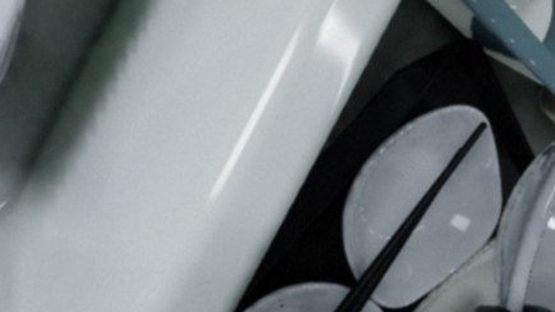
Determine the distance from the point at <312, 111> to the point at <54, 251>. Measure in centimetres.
9.7

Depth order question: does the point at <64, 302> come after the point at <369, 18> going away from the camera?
yes

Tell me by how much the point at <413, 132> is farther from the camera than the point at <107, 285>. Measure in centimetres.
17.5

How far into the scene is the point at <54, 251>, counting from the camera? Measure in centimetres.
13.9

